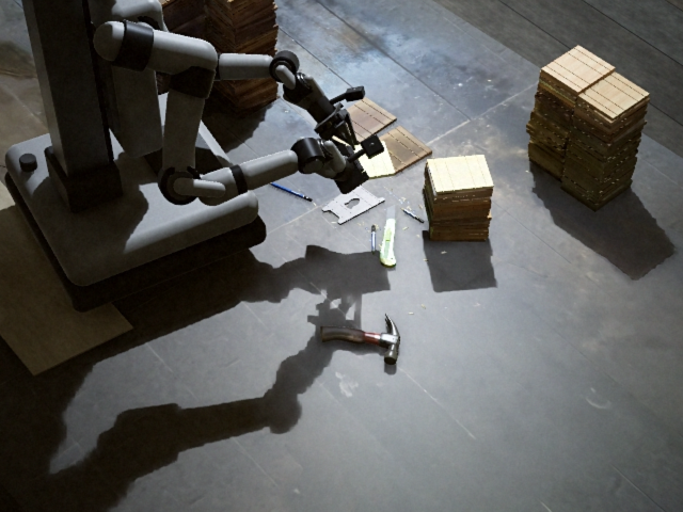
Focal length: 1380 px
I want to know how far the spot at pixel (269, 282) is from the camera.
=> Around 3.27 m.
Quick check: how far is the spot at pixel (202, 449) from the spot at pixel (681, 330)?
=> ~1.13 m
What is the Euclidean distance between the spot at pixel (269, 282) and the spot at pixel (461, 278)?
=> Estimated: 0.46 m.
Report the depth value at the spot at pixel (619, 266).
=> About 3.30 m from the camera.
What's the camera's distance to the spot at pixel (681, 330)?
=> Somewhere near 3.17 m.
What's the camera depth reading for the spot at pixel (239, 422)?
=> About 2.99 m from the camera.
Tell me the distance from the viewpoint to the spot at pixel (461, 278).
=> Looks like 3.28 m.
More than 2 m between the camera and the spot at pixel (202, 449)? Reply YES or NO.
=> YES
